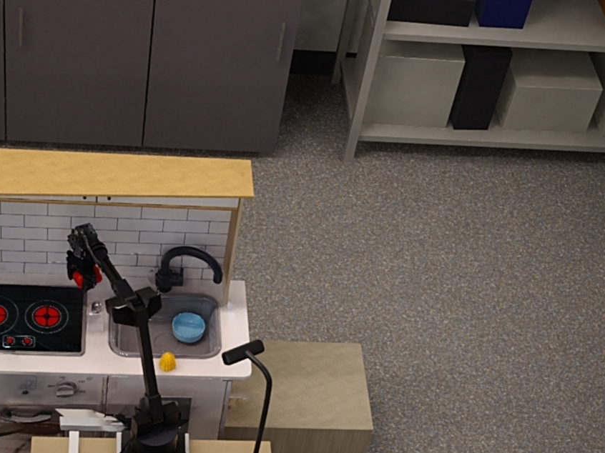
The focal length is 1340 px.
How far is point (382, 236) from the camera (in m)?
4.23
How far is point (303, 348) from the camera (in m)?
3.54
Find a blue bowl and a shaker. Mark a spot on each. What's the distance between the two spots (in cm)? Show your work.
Blue bowl: at (193, 331), depth ~ 322.6 cm
Shaker: at (96, 313), depth ~ 307.1 cm
Difference across the image ~ 22.3 cm
Depth difference = 322.6 - 307.1 = 15.5 cm
Distance = sqrt(difference across the image**2 + depth difference**2) = sqrt(22.3**2 + 15.5**2) = 27.2 cm
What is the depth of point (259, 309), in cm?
396.4
